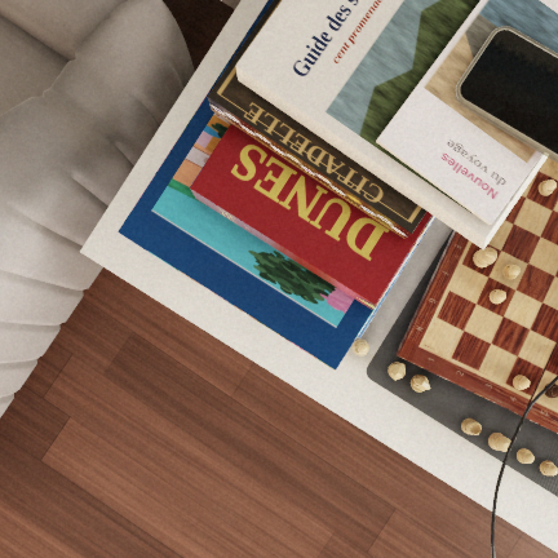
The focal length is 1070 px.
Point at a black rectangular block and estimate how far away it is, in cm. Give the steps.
Location: (390, 226)
Edges: (209, 104), (407, 236)
Apparent size = sqrt((407 - 209)^2 + (236 - 104)^2) = 238 px
True size ≈ 19.9 cm
Distance = focal length * true size / apparent size = 1070 * 19.9 / 238 = 89.5 cm
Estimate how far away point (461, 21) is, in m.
0.831
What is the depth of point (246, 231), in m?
0.982
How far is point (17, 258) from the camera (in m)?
1.150
